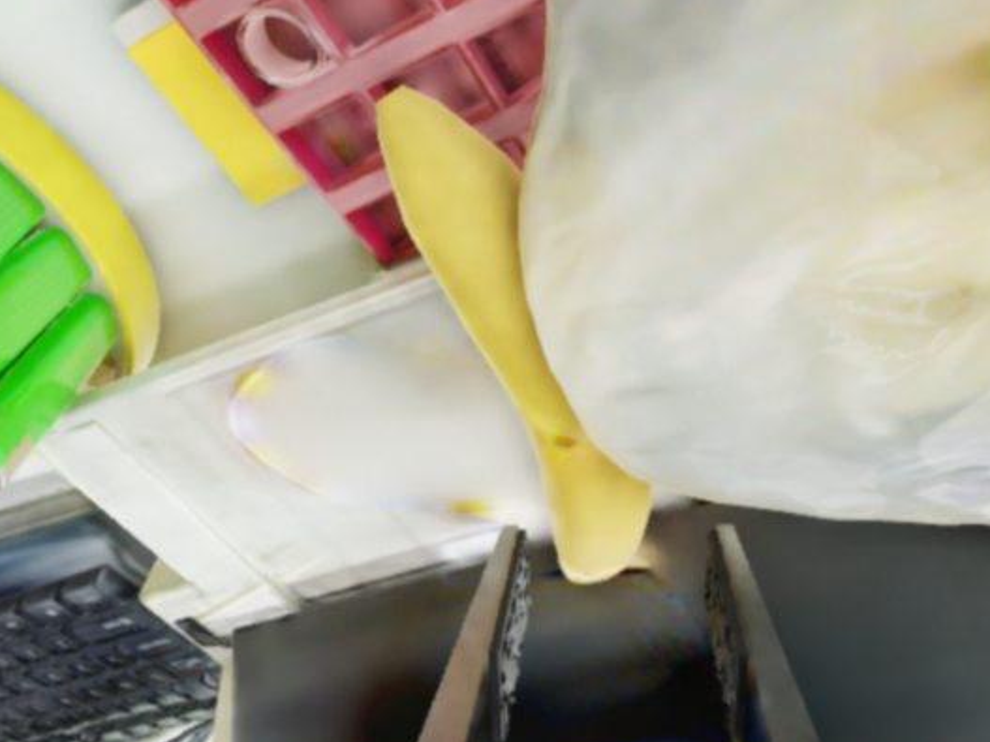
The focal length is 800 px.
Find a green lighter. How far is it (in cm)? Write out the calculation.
Position in the image: (44, 387)
Edges: (11, 369), (63, 411)
Size in pixels = √((63 - 11)² + (411 - 369)²) = 67 px
Real size ≈ 1.8 cm
Distance = focal length × real size / size in pixels = 800 × 1.8 / 67 = 21.5 cm
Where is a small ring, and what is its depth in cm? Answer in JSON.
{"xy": [278, 68], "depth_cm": 20.7}
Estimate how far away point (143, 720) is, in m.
0.418
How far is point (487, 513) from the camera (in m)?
0.266
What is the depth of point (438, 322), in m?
0.215
